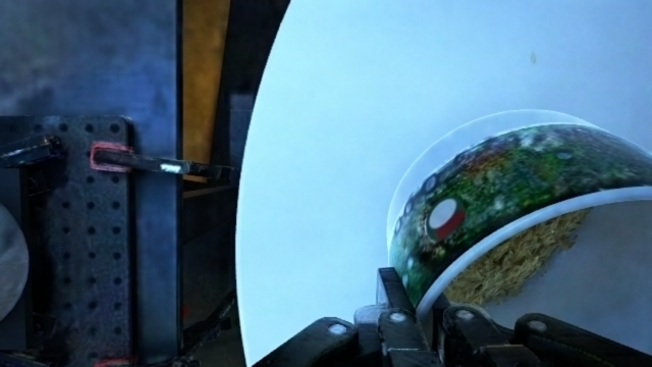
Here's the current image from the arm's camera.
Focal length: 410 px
Looking through the camera, pixel (379, 34) is about 25.4cm away.
Looking at pixel (383, 285) and pixel (636, 315), the one further back is pixel (636, 315).
The camera is separated from pixel (257, 244) by 25.9cm.
Looking at pixel (107, 229) and pixel (590, 83), the one further back is pixel (107, 229).
Relative to the camera, pixel (136, 56) sits at a depth of 42.2cm.
